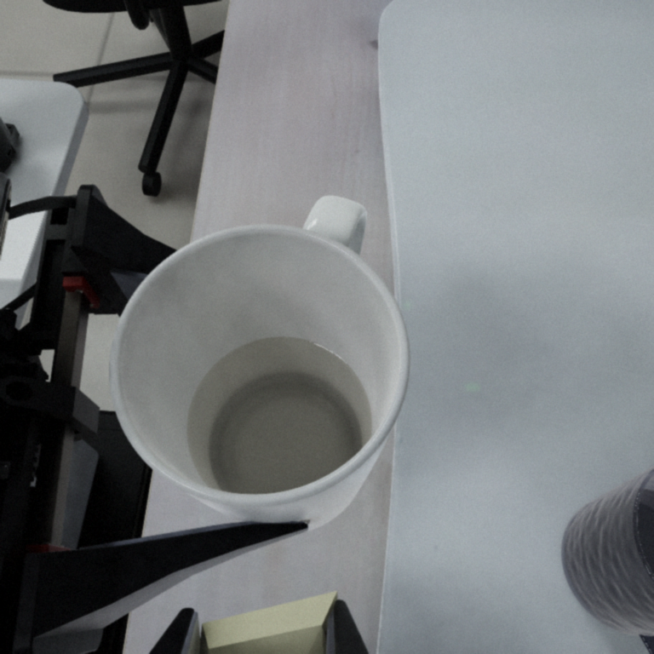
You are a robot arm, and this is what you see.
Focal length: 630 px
which one closer to camera, the white cup seen at column 216, row 378 or pixel column 102, row 67?
[A] pixel column 102, row 67 [B] the white cup seen at column 216, row 378

[B]

Pixel column 344, row 540 or pixel column 573, row 91: which one is nearer the camera?
[A] pixel column 573, row 91 [B] pixel column 344, row 540

[B]

What's the depth of pixel column 482, row 444 in this frame?
[A] 0.39 m [B] 0.19 m

[A]

If you measured straight from pixel column 102, row 67 to the white cup seen at column 216, row 378 with a ruler, what would you get?
[A] 1.49 m [B] 2.71 m

[A]

